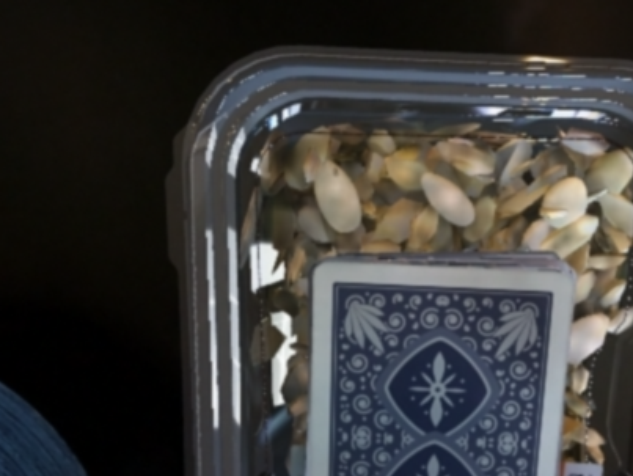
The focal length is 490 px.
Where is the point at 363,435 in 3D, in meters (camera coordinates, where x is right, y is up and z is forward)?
(0.013, -0.050, 0.121)

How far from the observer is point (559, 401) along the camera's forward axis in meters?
0.109

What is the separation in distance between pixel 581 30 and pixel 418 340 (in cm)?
14.1

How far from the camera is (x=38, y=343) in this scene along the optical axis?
0.208m

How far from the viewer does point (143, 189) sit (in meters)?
0.217

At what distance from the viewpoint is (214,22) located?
206 millimetres

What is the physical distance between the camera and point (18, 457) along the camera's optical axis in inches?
7.17

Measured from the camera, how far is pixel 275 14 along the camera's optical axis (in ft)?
0.657

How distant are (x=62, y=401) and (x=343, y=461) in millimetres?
112

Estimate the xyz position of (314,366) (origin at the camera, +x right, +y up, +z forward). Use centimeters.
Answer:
(0.1, -3.2, 12.2)

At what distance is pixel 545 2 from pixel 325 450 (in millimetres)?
174

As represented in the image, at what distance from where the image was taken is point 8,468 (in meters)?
0.183

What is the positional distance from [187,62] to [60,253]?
93 mm

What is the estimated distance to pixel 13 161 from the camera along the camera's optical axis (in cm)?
22.8

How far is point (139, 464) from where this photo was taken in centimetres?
20.0

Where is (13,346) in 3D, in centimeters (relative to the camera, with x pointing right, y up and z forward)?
(-10.2, -4.0, 20.0)

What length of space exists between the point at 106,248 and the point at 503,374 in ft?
0.560
